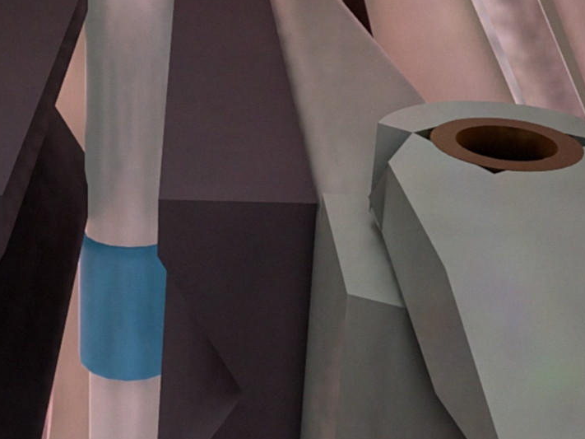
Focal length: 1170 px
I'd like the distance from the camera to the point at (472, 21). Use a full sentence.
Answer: The distance from the camera to the point at (472, 21) comes out to 0.139 meters.
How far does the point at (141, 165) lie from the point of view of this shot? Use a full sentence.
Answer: Along the camera's viewing axis, the point at (141, 165) is 0.099 meters out.
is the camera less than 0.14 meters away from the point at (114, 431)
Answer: yes
